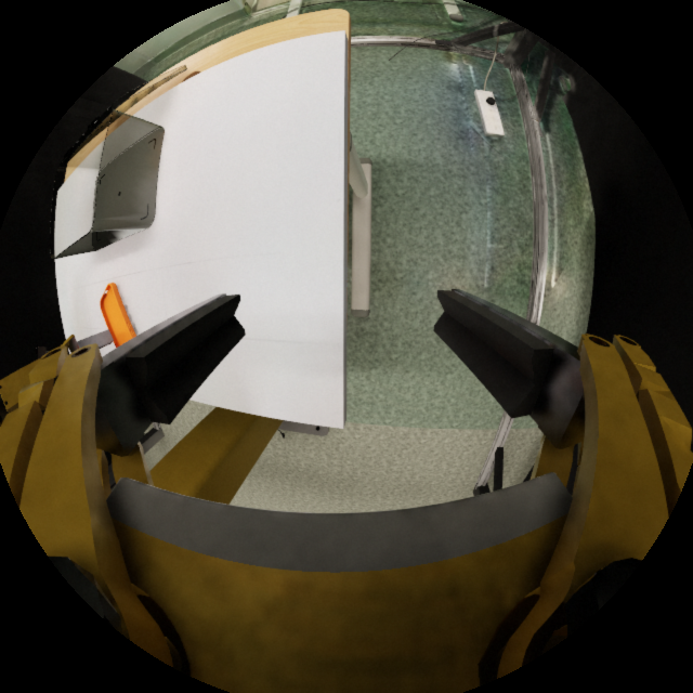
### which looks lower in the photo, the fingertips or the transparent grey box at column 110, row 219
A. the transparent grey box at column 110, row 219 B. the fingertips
B. the fingertips

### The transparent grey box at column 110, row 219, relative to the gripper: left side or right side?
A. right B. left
B. left

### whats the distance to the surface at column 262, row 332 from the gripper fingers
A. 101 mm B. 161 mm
B. 161 mm

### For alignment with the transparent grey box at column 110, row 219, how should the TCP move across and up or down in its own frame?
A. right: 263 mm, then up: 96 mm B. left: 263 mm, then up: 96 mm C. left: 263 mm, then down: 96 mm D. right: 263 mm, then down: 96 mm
B. left: 263 mm, then up: 96 mm

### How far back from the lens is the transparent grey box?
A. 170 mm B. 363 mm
A. 170 mm

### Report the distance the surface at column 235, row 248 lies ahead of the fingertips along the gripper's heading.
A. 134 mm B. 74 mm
A. 134 mm

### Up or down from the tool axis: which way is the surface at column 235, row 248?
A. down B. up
B. up

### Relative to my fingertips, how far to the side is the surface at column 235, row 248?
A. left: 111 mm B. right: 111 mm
A. left: 111 mm

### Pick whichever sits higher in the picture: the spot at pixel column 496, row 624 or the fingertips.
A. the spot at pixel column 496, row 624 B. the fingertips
B. the fingertips

